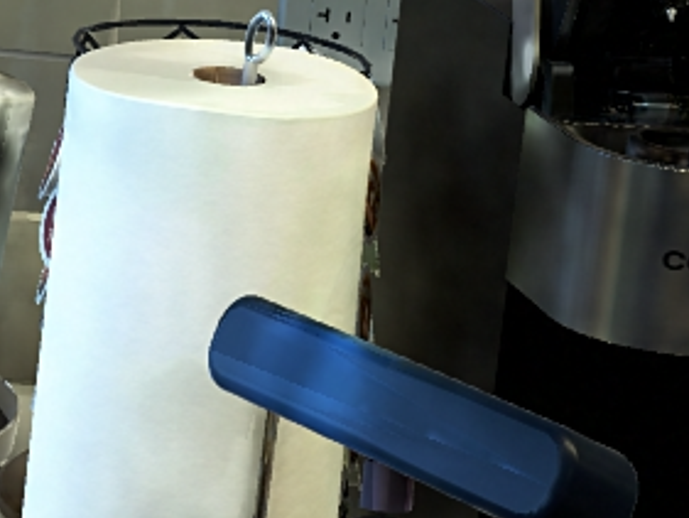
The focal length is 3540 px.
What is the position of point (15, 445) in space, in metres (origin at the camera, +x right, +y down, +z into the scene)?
(-0.193, 0.110, 2.082)

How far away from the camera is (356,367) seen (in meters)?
1.099

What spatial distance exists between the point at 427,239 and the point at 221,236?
35.1 centimetres

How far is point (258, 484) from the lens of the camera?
1599 mm

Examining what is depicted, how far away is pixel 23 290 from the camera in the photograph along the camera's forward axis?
217.5 cm

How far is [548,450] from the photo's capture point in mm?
1029

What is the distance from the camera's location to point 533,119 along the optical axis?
5.763 ft

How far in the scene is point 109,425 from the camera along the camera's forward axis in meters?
1.603

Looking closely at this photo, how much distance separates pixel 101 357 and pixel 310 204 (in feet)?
0.389

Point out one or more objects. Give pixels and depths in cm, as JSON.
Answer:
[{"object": "paper towel roll", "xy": [121, 455], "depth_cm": 160.4}]

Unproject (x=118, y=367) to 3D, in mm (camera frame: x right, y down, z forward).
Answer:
(-101, 49, 1595)

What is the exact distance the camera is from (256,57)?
1619 millimetres

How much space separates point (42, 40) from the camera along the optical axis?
2147 mm
